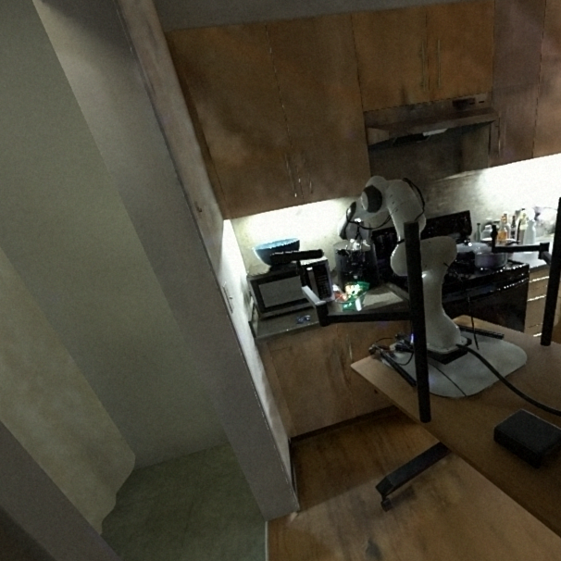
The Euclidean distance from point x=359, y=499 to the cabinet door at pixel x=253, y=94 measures 7 feet.
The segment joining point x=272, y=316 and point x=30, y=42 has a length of 5 feet.
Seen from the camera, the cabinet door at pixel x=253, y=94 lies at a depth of 6 feet.
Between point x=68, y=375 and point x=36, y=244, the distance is 2 feet.
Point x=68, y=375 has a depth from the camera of 6 feet.
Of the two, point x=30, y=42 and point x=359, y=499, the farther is point x=30, y=42.
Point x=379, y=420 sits 6 feet from the camera.
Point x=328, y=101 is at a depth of 6 feet.
